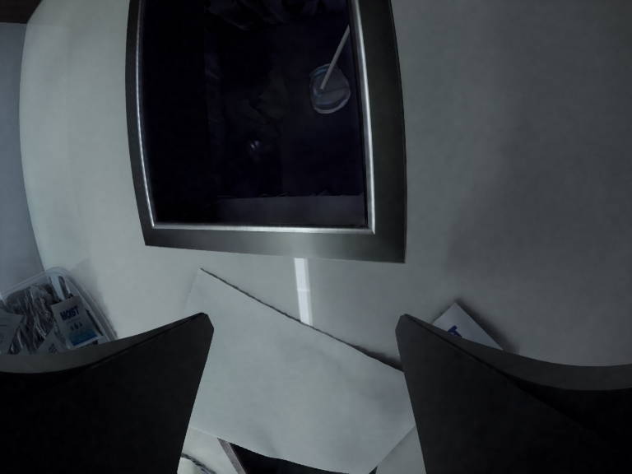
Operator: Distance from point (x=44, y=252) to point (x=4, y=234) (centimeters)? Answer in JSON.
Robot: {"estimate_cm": 8.2}
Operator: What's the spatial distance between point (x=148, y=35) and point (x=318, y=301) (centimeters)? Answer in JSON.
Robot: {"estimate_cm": 22.8}
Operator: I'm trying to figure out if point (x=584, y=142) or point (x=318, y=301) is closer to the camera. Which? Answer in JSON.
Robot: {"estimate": "point (x=584, y=142)"}
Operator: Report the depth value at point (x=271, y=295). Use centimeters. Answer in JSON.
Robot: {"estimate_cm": 16.9}
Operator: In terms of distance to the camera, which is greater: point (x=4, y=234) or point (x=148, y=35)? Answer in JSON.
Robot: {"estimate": "point (x=4, y=234)"}
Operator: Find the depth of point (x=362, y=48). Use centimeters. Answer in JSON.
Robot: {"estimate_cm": 11.0}
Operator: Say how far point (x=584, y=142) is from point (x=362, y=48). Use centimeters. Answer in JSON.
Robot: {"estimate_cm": 11.8}
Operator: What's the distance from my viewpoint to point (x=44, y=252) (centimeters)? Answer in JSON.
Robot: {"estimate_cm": 30.6}
